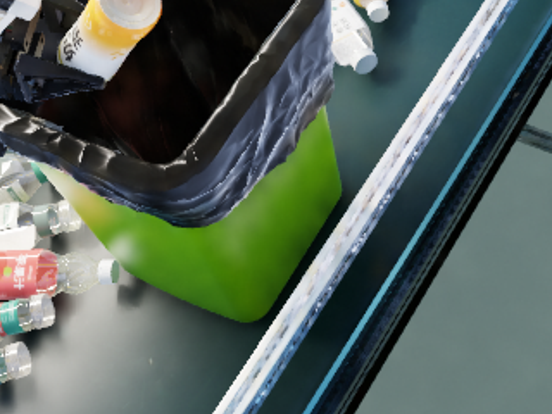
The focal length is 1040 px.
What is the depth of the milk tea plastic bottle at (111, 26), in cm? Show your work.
Actual span ≈ 5.4 cm
Edges: (84, 9), (137, 42)
Span in the image = sqrt((137 - 84)^2 + (42 - 9)^2) = 62 px
Distance from the camera = focal length * actual span / span in the image = 1040 * 5.4 / 62 = 90.6 cm
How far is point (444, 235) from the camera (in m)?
1.36
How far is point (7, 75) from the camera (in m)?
1.00
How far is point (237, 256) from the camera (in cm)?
114.4
